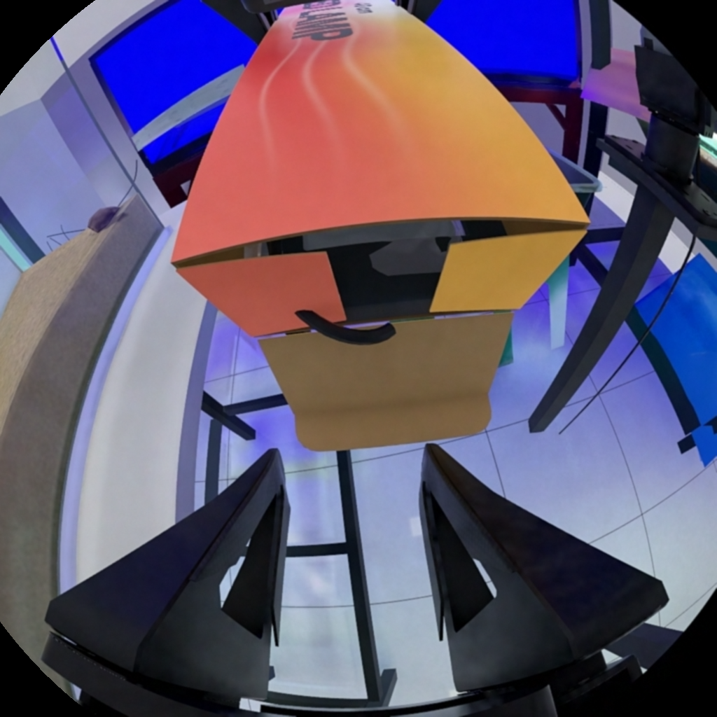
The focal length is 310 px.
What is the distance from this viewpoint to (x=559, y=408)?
61.9 centimetres

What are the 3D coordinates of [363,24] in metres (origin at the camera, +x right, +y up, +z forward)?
(0.002, 0.151, 0.079)

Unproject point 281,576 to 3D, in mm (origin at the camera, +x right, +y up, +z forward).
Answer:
(-23, -65, 74)

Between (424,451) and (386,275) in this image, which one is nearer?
(386,275)

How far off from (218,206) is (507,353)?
0.891 meters

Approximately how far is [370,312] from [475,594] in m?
0.084

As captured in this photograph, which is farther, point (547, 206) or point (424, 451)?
point (424, 451)

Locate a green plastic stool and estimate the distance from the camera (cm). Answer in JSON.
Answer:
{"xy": [557, 292], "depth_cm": 66.0}

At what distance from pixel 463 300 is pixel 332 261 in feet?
0.110

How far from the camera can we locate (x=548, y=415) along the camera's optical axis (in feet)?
2.150

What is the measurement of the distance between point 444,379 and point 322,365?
0.040m

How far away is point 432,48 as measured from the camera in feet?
0.211

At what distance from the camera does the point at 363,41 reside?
6.9 centimetres

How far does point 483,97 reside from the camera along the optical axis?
0.053 meters

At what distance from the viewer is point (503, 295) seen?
2.67 inches

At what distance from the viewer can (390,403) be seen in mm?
108

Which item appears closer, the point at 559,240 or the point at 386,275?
the point at 559,240

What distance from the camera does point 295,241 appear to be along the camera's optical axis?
7.6cm
